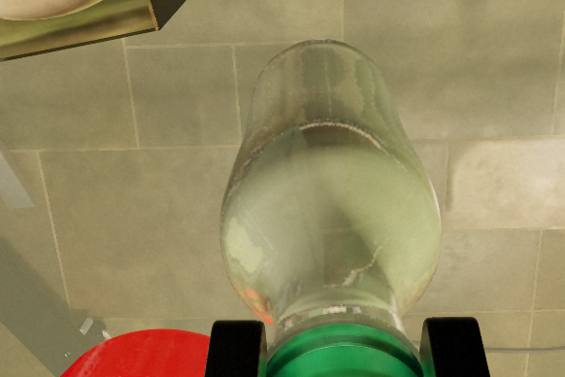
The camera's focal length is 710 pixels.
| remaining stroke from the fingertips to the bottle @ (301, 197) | 3.6 centimeters |
